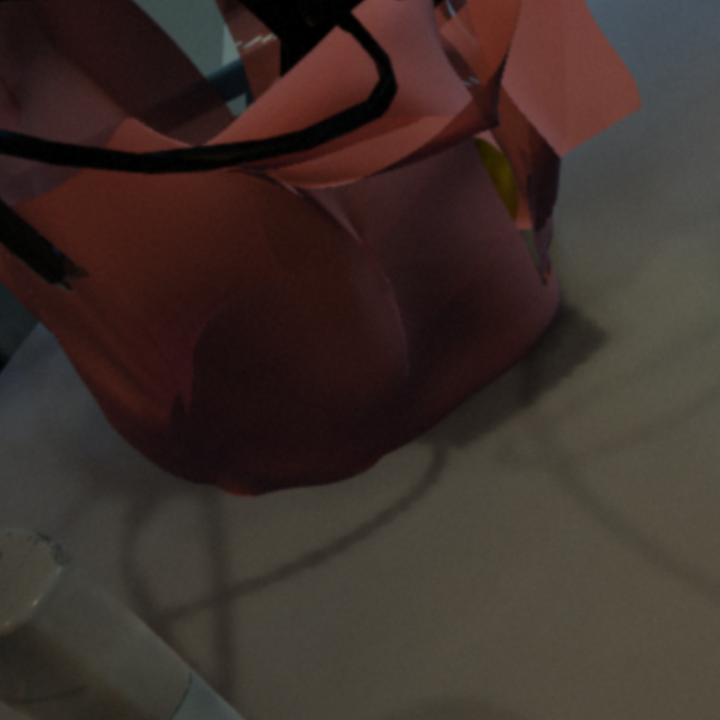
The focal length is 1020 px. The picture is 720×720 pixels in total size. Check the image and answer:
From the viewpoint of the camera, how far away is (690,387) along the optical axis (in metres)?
0.33

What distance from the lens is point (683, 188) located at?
41.8 centimetres

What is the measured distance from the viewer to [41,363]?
578mm

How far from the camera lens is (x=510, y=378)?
0.38m

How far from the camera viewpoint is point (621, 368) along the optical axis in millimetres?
354

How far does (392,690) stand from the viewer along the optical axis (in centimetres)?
29.3

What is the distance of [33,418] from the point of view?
0.54 meters
